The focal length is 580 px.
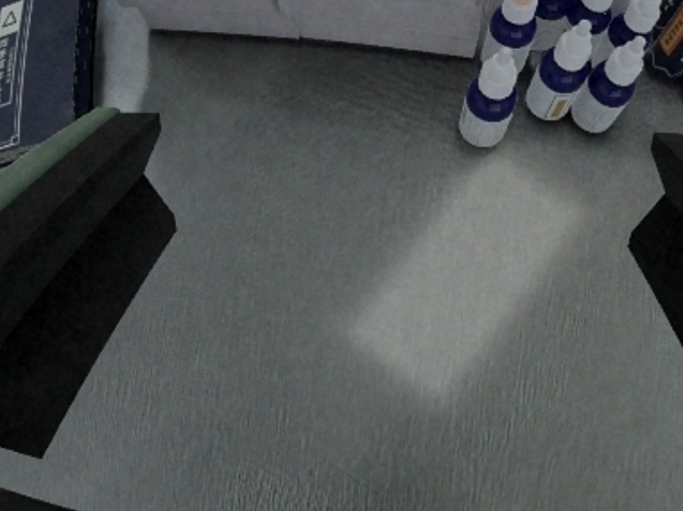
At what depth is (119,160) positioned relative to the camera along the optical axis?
74 millimetres

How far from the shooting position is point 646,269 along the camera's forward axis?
81 millimetres

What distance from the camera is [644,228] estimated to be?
84 millimetres

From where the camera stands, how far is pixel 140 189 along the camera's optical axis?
9.0cm

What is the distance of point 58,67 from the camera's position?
0.388 m

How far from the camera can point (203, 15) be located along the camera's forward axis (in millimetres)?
408

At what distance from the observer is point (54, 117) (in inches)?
14.91

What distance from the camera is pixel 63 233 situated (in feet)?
0.205

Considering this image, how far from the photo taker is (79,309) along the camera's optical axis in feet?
0.228

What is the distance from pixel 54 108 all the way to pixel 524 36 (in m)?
0.338

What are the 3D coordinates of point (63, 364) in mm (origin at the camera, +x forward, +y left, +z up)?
(64, 34, -14)

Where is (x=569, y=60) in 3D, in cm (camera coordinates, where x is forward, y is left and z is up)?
(31.5, -13.7, 11.7)

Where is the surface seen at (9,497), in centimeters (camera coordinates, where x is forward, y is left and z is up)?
(2.9, 2.0, -1.5)
